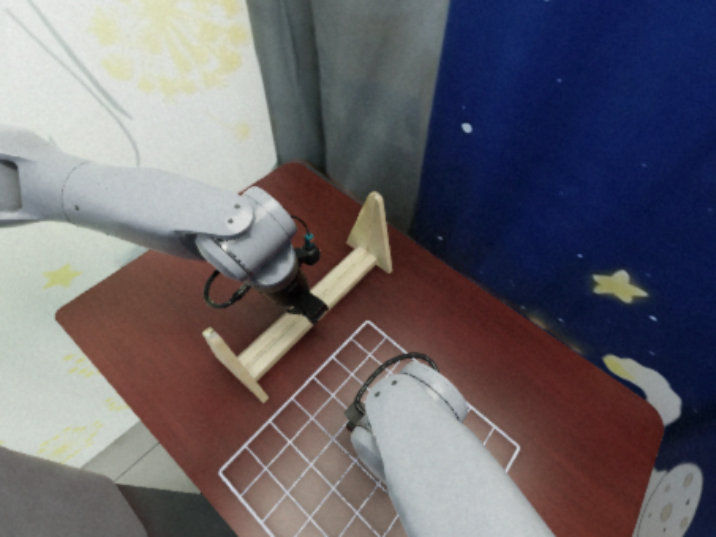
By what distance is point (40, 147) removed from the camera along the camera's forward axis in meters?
0.450

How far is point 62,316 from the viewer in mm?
731

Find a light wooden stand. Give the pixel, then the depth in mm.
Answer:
(373,236), 750 mm

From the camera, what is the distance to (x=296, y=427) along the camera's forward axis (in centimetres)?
63.5

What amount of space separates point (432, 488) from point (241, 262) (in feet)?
0.960

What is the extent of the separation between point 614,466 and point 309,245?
0.637 meters

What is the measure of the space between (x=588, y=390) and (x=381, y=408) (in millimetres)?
567

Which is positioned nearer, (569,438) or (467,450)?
(467,450)

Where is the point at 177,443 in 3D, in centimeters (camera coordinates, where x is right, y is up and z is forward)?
(-28.5, -28.1, 62.0)

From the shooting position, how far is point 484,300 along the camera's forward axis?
2.554ft

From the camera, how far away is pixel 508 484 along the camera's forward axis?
9.37 inches

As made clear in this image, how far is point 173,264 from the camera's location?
80.1 cm

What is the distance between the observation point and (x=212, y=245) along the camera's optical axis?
1.350 ft

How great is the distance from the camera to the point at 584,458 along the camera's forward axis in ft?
2.023

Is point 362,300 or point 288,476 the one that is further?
point 362,300

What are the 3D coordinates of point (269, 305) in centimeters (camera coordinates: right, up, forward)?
(-17.3, -7.5, 75.7)

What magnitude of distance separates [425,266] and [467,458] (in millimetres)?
589

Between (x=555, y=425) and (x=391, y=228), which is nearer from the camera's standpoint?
(x=555, y=425)
